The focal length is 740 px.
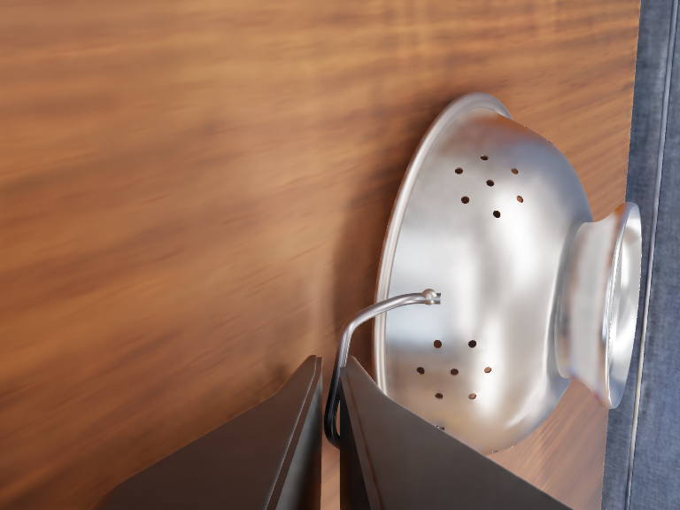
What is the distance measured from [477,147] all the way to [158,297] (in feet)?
0.26

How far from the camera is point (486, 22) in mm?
190

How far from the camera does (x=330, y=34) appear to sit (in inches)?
5.58

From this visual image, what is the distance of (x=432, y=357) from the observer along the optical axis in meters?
0.15

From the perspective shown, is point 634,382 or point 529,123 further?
point 634,382

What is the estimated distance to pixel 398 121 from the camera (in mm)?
166

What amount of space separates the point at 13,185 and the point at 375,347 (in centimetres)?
7.9

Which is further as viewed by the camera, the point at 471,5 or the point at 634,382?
the point at 634,382

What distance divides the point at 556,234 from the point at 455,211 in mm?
24

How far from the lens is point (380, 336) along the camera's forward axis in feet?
0.49

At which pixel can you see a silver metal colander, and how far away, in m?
(573, 300), 0.160 m

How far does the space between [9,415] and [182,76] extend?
0.06 m

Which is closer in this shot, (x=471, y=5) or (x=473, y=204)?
(x=473, y=204)

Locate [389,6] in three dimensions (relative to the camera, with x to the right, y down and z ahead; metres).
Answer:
(0.010, -0.052, 0.155)

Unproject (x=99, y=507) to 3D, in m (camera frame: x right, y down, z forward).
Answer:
(-0.025, 0.027, 0.078)

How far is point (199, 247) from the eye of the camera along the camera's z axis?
0.12 metres

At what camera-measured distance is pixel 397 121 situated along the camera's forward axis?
166 millimetres

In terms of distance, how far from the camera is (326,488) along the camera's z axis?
0.561 ft
